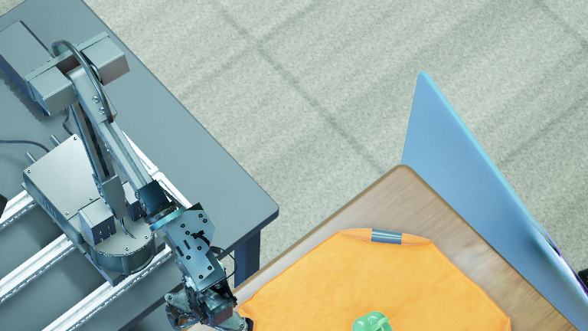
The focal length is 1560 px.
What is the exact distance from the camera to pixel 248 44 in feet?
9.952

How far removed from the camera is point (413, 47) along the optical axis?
9.987 ft

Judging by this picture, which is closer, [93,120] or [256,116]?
[93,120]

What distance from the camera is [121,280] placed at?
1.992m

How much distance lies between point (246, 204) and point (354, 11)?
1074 mm

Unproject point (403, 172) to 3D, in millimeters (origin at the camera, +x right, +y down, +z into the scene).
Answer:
(144, 10, 2040)

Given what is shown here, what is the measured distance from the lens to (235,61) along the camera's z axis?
3.014m

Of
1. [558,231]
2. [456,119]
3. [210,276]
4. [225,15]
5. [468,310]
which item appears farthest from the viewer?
[225,15]

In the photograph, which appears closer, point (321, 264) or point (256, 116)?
point (321, 264)

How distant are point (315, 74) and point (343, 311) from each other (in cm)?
112.5

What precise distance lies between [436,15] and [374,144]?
12.71 inches

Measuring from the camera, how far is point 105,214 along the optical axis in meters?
1.886

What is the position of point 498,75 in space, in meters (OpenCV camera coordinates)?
(0.397, -0.174, 3.019)

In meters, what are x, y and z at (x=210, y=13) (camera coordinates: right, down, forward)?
(-0.165, -0.299, 3.066)

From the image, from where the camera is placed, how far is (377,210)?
2012 millimetres

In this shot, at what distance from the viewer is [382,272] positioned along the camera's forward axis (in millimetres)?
1967

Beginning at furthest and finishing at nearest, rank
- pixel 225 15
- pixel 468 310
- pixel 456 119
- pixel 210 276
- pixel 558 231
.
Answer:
pixel 225 15 → pixel 558 231 → pixel 456 119 → pixel 468 310 → pixel 210 276

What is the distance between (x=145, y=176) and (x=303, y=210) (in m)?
1.200

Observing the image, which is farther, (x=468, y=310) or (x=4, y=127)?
(x=4, y=127)

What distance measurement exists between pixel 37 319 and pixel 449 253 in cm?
53.5

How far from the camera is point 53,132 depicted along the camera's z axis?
212.8 centimetres

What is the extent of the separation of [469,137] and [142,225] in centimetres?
45.6

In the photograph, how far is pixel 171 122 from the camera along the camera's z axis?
7.025 ft
